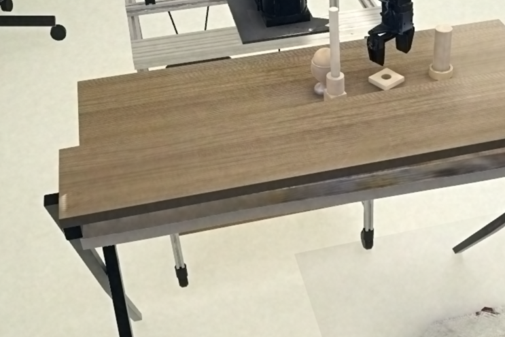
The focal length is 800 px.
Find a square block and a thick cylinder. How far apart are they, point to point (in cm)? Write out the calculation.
Square block: at (378, 79), depth ≈ 136.9 cm
Thick cylinder: at (438, 57), depth ≈ 136.3 cm
Difference in the image plane ≈ 10.8 cm
Depth difference = 136.9 - 136.3 = 0.6 cm
Distance = √(difference in the image plane² + depth difference²) = √(10.8² + 0.6²) = 10.8 cm
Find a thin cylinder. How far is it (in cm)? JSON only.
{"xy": [334, 44], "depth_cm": 124.0}
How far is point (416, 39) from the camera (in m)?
1.498
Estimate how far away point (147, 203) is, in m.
0.922
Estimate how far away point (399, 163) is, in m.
0.991
